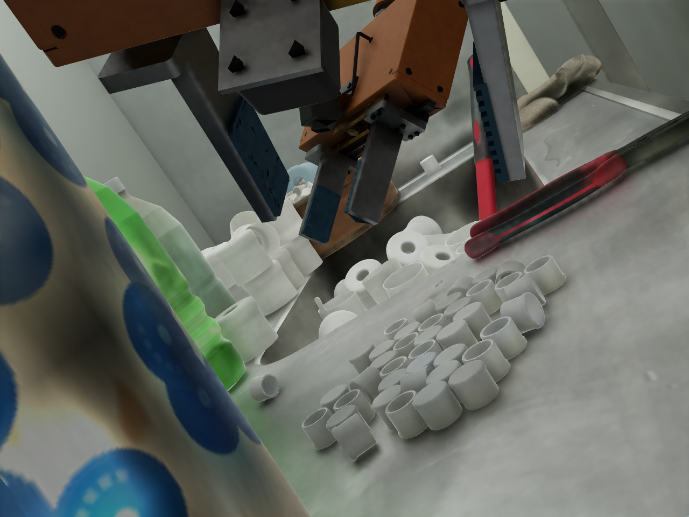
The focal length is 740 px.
- measured depth of the small hollow cylinder seen at [265, 382] (metres): 0.61
- pixel [455, 210] z distance from camera (metres): 1.16
- camera range to the beige cloth seen at [536, 99] (metres): 1.03
